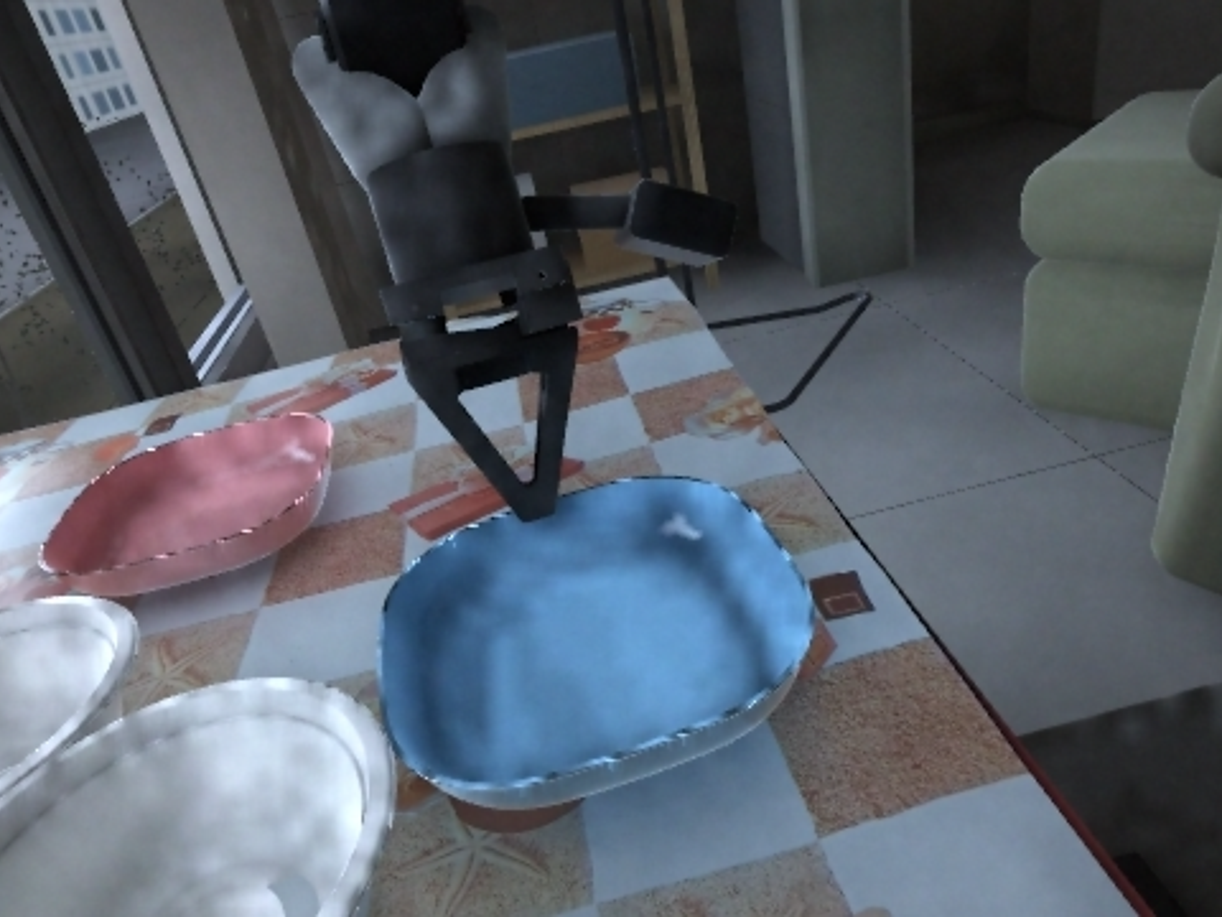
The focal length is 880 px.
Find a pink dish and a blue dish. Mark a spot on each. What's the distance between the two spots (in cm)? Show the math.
Pink dish: at (212, 508), depth ≈ 50.6 cm
Blue dish: at (576, 645), depth ≈ 32.5 cm
Offset across the image ≈ 22.4 cm
Depth offset = 50.6 - 32.5 = 18.1 cm
Distance = √(offset across the image² + depth offset²) = √(22.4² + 18.1²) = 28.8 cm
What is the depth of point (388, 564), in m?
0.429
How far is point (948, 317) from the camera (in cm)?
188.1
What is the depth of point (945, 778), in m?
0.265
